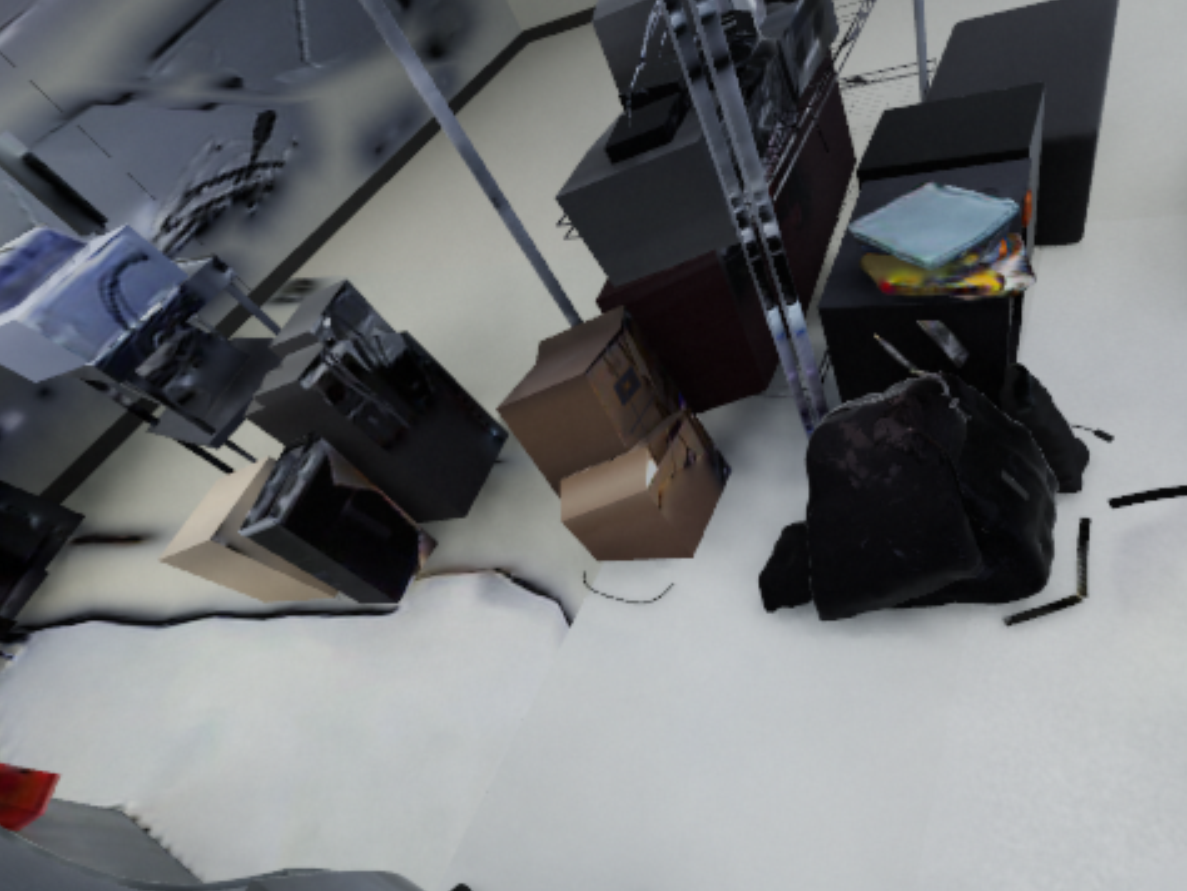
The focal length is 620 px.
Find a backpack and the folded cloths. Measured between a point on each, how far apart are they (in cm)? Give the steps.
Backpack: pixel (985, 499), depth ~ 102.0 cm
Folded cloths: pixel (975, 254), depth ~ 101.1 cm
Offset across the image ~ 40.3 cm
Depth offset = 102.0 - 101.1 = 0.9 cm
Total distance = sqrt(offset across the image**2 + depth offset**2) = sqrt(40.3**2 + 0.9**2) = 40.3 cm
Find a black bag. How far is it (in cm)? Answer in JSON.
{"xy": [1017, 386], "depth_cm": 108.2}
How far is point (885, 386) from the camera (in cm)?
130.7
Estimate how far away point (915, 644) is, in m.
1.19
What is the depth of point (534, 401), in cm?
127.2
